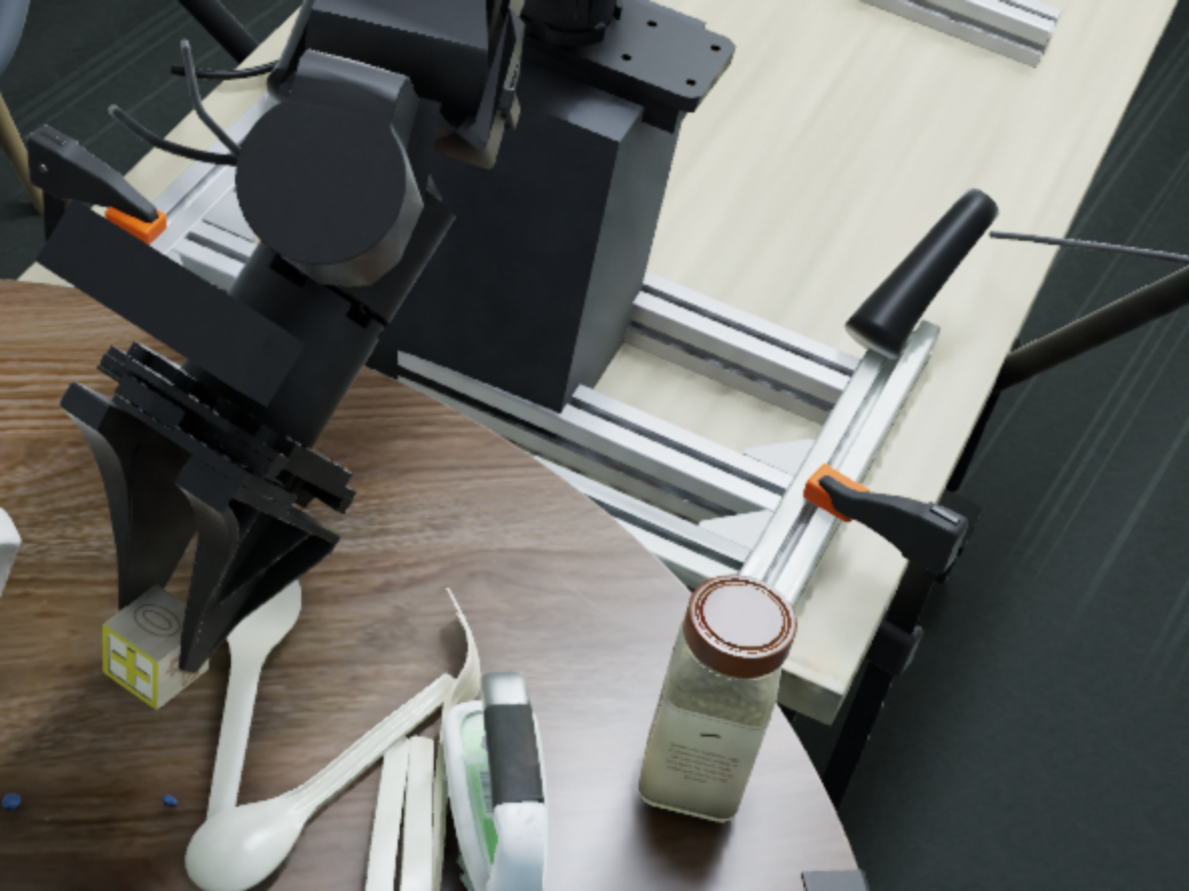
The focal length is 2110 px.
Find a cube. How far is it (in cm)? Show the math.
Position in the image: (137, 639)
Edges: (122, 610), (184, 688)
Apparent size = √((184 − 122)² + (688 − 610)²) = 100 px
Physical size ≈ 4.0 cm
Distance from the camera = focal length × physical size ÷ apparent size = 2110 × 4.0 ÷ 100 = 84.4 cm
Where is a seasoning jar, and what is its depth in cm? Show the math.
Position in the image: (683, 739)
Edges: (655, 710), (763, 742)
Apparent size = √((763 − 655)² + (742 − 710)²) = 113 px
Physical size ≈ 4.5 cm
Distance from the camera = focal length × physical size ÷ apparent size = 2110 × 4.5 ÷ 113 = 84.0 cm
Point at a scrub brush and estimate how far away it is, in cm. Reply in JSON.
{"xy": [477, 747], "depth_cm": 85.7}
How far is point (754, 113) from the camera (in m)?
1.640
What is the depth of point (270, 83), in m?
1.473
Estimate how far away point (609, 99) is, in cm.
120.3
